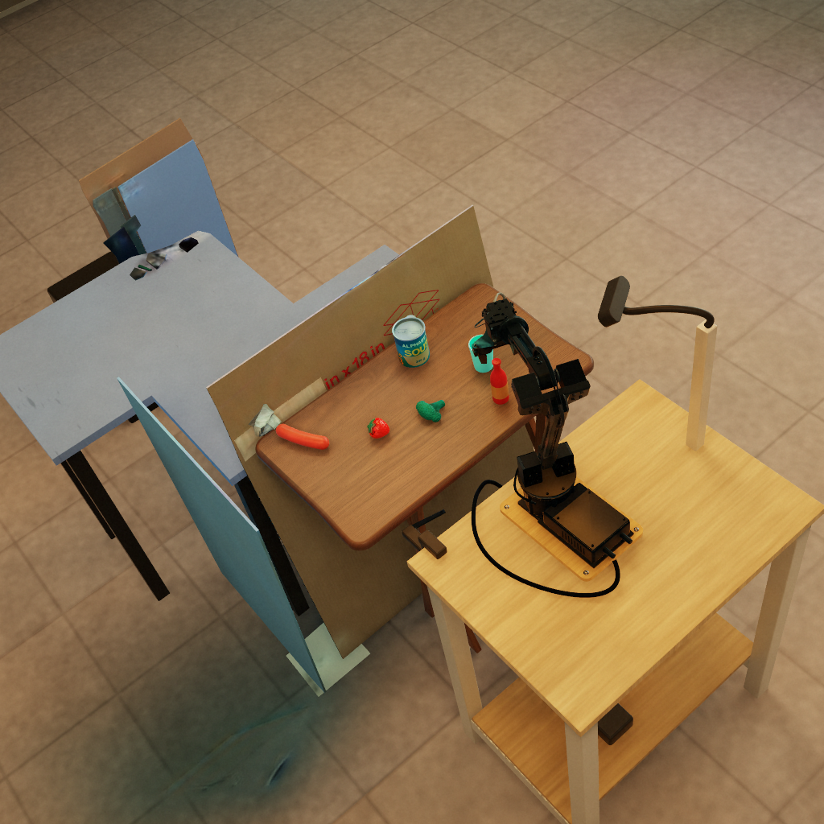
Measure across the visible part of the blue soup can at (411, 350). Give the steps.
Physical size ≈ 6.4 cm
Opposite edges: (397, 353), (428, 347)
Size in the image = √((428 - 397)² + (353 - 347)²) = 32 px
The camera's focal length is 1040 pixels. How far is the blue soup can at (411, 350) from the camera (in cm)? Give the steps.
Distance = focal length · physical size / size in the image = 1040 · 6.4 / 32 = 208.0 cm
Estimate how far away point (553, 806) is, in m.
2.045
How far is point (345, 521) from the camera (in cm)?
185.9
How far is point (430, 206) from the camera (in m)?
3.506
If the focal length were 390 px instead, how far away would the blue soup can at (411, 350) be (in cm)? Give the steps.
Distance = focal length · physical size / size in the image = 390 · 6.4 / 32 = 78.0 cm
